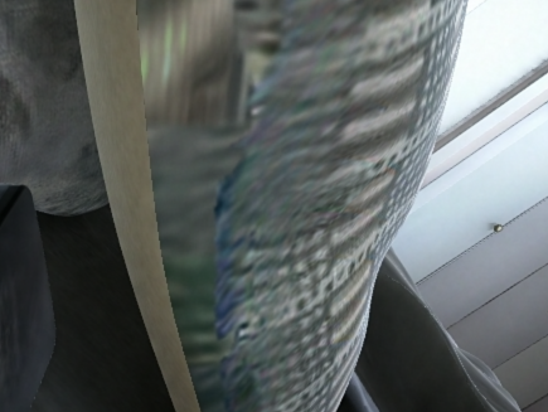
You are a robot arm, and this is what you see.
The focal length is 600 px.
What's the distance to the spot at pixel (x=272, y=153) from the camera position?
141 millimeters
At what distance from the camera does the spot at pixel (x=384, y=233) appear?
209 millimeters
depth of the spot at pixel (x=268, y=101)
131 millimeters
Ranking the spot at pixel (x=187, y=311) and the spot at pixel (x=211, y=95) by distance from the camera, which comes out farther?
the spot at pixel (x=187, y=311)
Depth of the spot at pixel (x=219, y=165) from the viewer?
138 millimeters
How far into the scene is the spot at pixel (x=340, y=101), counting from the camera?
140 millimeters
